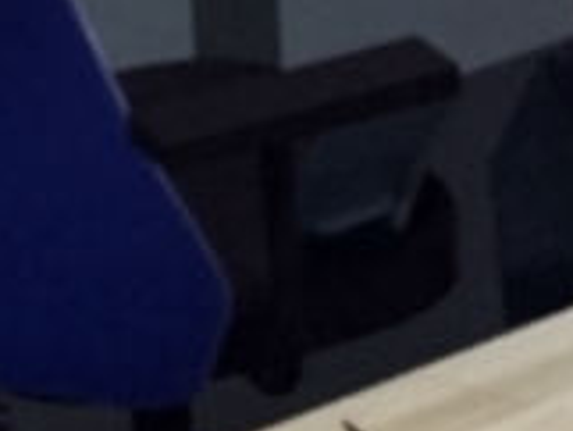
**Question:** Need depth of the surface at (218, 229) from the camera.
A: 3.96 m B: 2.38 m
**Answer:** A

**Question:** What's the z-distance of the surface at (421, 247) from the camera?
A: 3.91 m B: 1.51 m C: 6.30 m D: 2.43 m
**Answer:** A

**Question:** How far does the surface at (411, 80) lie from the point of view of this shot?
A: 3.70 m B: 2.08 m
**Answer:** A

**Question:** Tell me how far into the scene the surface at (357, 325) sits, measured from the camera.
A: 2.61 m B: 5.77 m C: 3.88 m D: 8.58 m
**Answer:** C

**Question:** What's the distance to the surface at (236, 329) from the camera position?
A: 0.95 m B: 1.91 m C: 3.83 m D: 7.67 m
**Answer:** C

**Question:** Can you tell how far the surface at (439, 69) is from the camera?
A: 1.18 m B: 0.66 m C: 2.09 m D: 3.72 m
**Answer:** D

**Question:** What is the Euclidean distance between the surface at (439, 69) and the surface at (236, 329)?
A: 0.28 m B: 0.54 m C: 1.03 m
**Answer:** A

**Question:** So is the surface at (275, 283) further from the camera than 8 m, would you say?
A: Yes B: No
**Answer:** B

